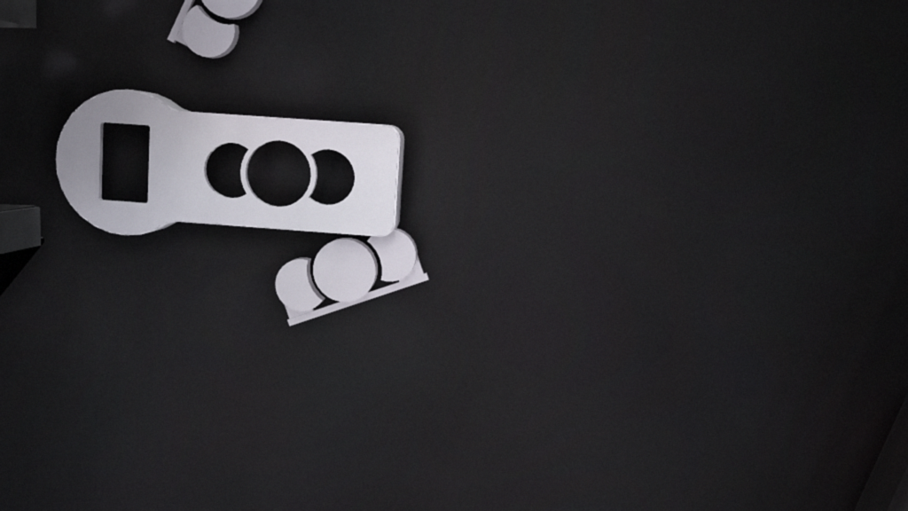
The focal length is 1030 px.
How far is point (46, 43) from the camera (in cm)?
17.6
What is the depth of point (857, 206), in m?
0.170
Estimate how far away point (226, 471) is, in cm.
18.3
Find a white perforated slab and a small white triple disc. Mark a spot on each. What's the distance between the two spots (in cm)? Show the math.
White perforated slab: pixel (374, 189), depth ≈ 16.9 cm
Small white triple disc: pixel (354, 262), depth ≈ 17.4 cm
Offset across the image ≈ 1.3 cm
Depth offset = 17.4 − 16.9 = 0.5 cm
Total distance = √(offset across the image² + depth offset²) = √(1.3² + 0.5²) = 1.4 cm
